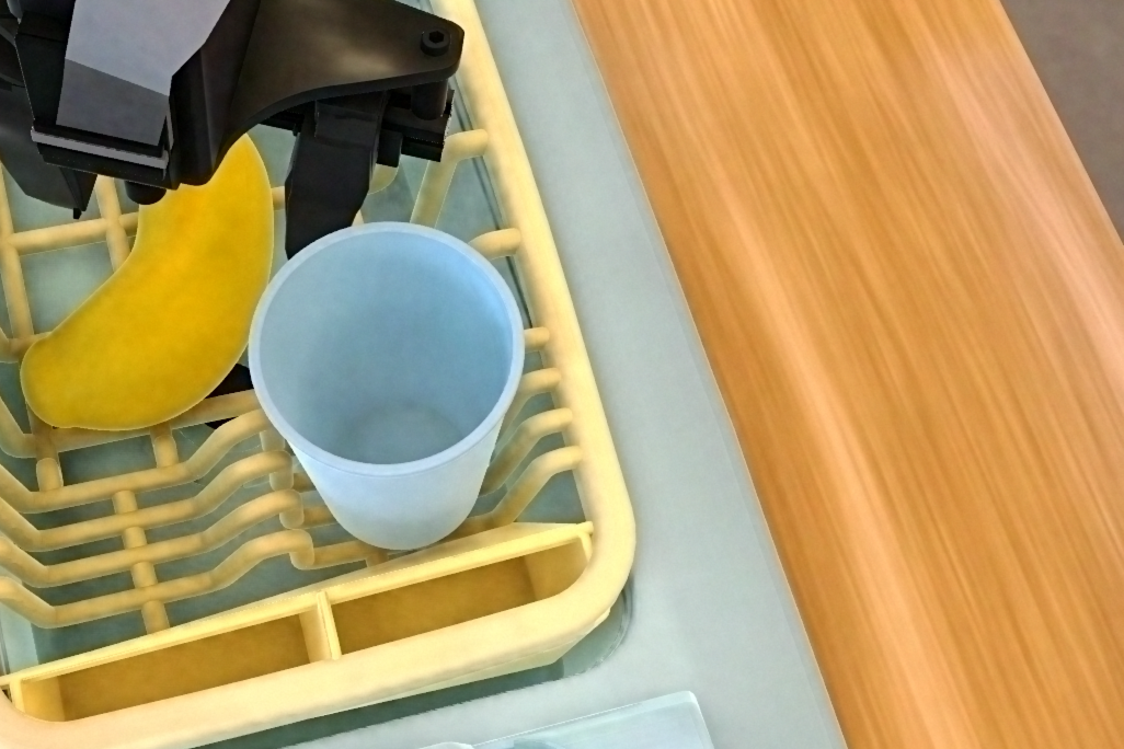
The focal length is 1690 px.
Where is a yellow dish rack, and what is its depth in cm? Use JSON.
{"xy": [114, 703], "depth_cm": 33.8}
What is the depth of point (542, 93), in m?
0.365
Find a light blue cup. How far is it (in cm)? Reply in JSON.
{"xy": [377, 370], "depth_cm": 34.3}
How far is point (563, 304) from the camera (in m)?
0.334
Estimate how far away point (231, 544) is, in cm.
37.5
